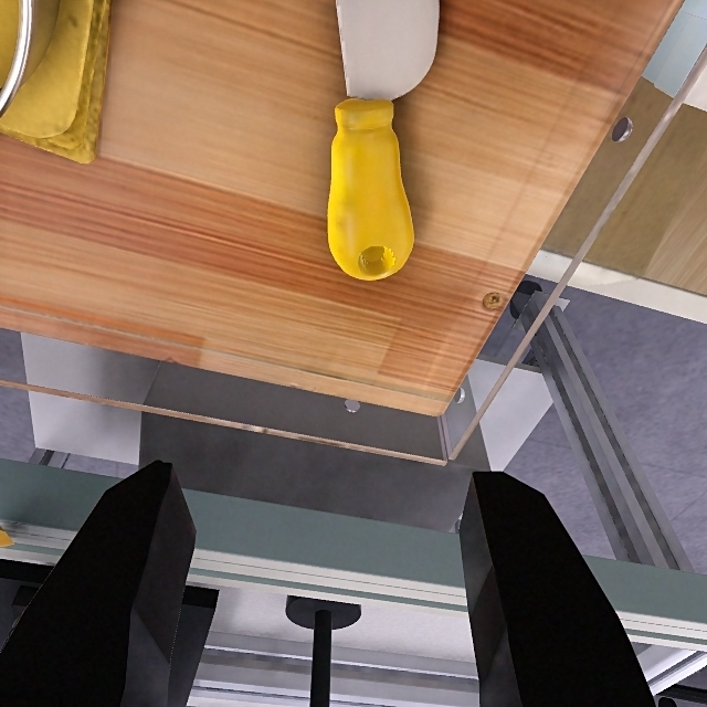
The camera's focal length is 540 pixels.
Answer this for the image: the silver pan @ (33, 41) closer to the camera than the spot at pixel (17, 631)?
A) Yes
B) No
B
Of the two, the toy knife @ (360, 183) and the spot at pixel (696, 294), which one is farther back?
A) the toy knife @ (360, 183)
B) the spot at pixel (696, 294)
B
Identify the one closer to the camera: the spot at pixel (706, 439) or the spot at pixel (48, 8).
A) the spot at pixel (48, 8)
B) the spot at pixel (706, 439)
A
